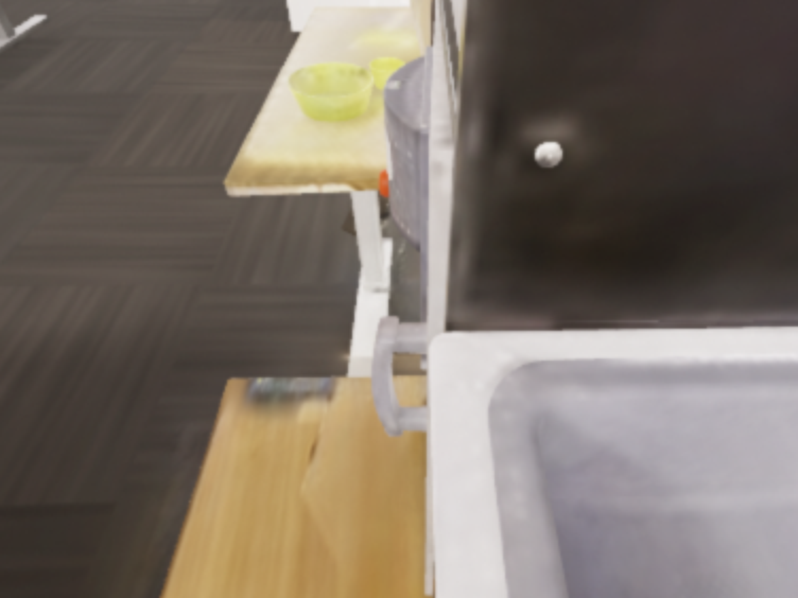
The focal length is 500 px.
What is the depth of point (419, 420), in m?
0.307
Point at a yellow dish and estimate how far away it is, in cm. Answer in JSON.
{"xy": [330, 81], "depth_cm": 72.3}
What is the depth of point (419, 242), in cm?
29.9
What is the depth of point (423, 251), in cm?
29.5
